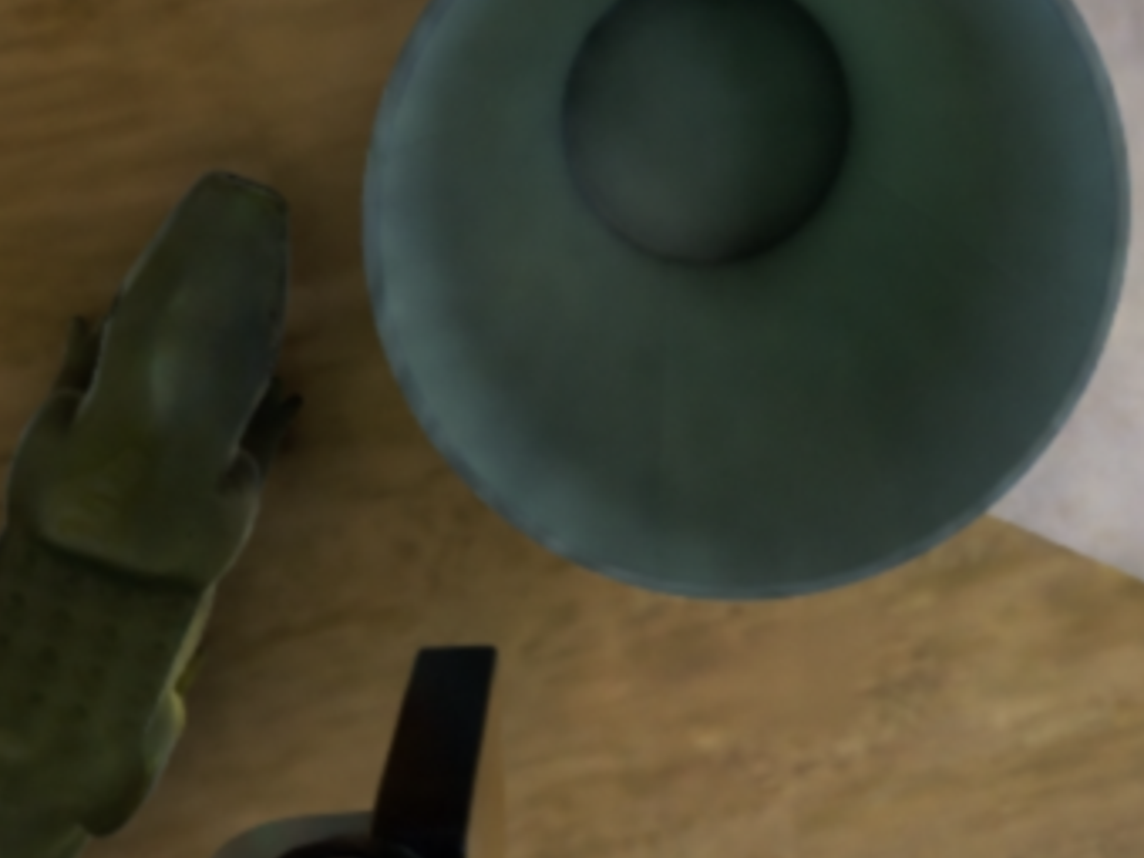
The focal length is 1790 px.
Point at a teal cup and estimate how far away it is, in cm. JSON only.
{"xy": [886, 227], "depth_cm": 29.3}
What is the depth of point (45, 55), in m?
0.315
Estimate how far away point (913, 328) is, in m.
0.264
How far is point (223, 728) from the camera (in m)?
0.365
